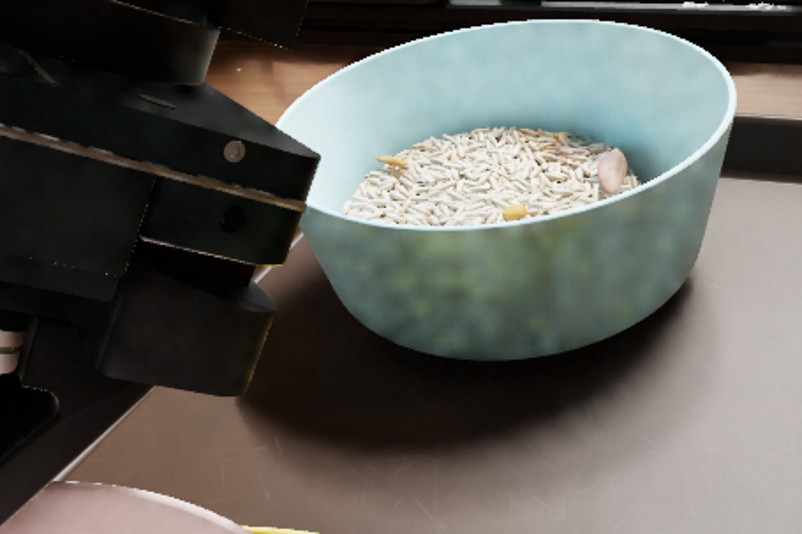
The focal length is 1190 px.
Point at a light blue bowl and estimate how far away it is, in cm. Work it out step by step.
Pixel: (397, 272)
Endpoints: (306, 238), (727, 140)
Apparent span = √((727 - 306)² + (238 - 140)²) = 432 px
Physical span ≈ 10.0 cm
Distance from the camera = focal length · physical span / apparent span = 1190 · 10.0 / 432 = 27.5 cm
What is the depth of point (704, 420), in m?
0.262
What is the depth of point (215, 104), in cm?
14.9
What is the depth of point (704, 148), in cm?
26.7
